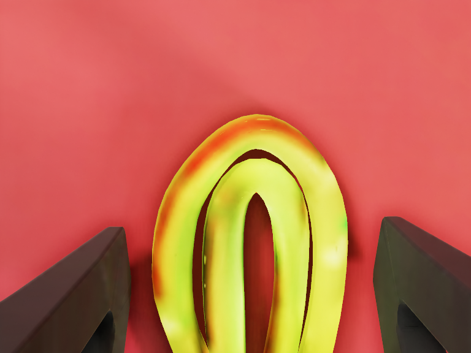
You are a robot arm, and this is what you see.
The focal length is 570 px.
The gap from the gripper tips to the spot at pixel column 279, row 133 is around 2.2 cm.
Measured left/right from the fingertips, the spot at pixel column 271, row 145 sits 0.3 cm to the right.
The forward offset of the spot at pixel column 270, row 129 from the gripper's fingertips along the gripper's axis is 0.6 cm.
